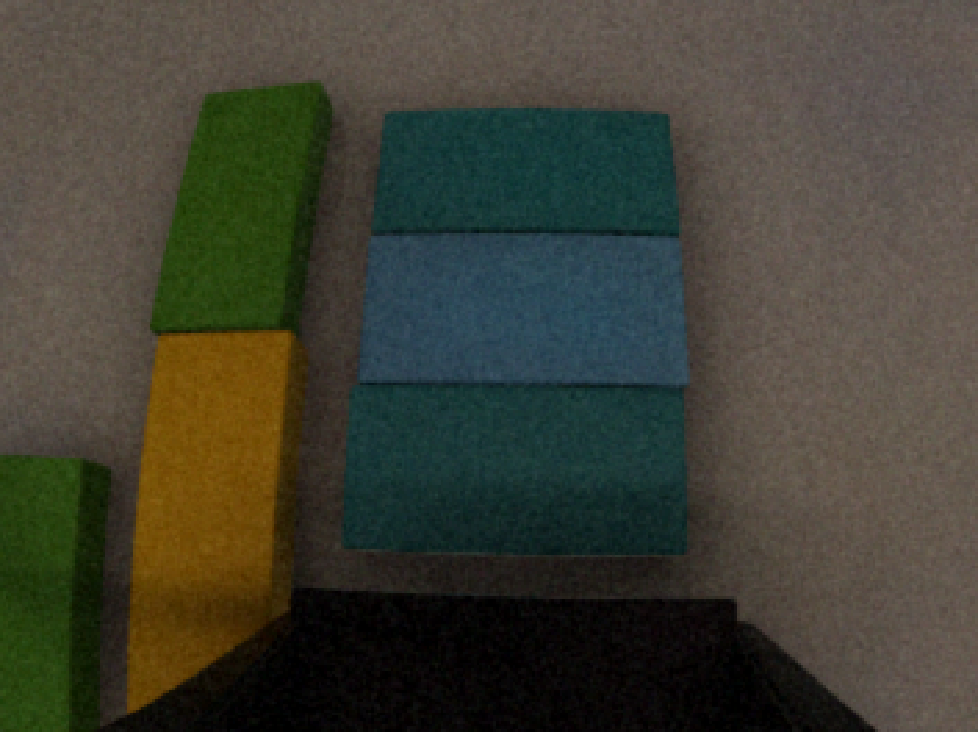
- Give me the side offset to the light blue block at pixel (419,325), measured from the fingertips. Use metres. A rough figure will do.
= left 0.02
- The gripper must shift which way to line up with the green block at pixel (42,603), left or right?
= left
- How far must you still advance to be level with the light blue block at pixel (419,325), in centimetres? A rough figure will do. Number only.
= 5
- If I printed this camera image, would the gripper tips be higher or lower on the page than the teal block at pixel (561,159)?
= lower
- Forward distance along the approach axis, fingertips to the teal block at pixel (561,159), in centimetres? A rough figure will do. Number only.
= 8
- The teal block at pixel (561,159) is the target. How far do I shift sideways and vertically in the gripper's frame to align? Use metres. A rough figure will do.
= right 0.01, up 0.06
